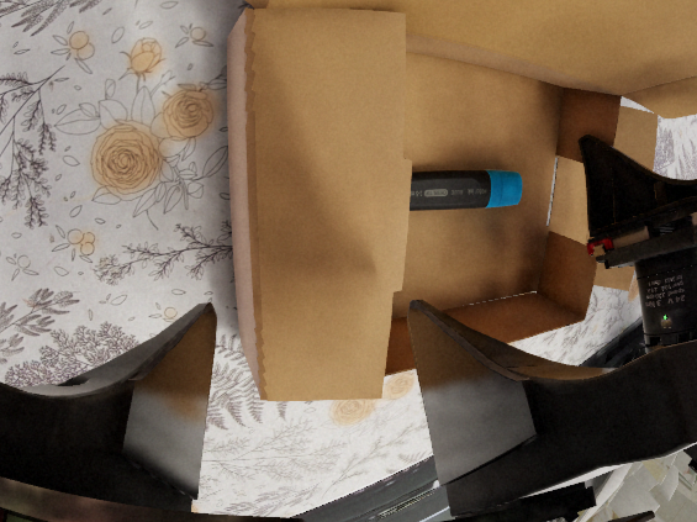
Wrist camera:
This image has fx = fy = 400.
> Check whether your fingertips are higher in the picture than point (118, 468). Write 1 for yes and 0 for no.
1.
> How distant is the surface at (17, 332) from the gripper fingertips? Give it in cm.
19.4 cm in a straight line.
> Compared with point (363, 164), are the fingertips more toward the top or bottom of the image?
The fingertips are closer to the bottom edge than point (363, 164).
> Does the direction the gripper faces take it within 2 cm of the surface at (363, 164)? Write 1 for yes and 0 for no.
0
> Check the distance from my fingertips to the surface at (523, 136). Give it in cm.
Roughly 22.9 cm.
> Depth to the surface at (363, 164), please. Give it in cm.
Close to 15.3 cm.
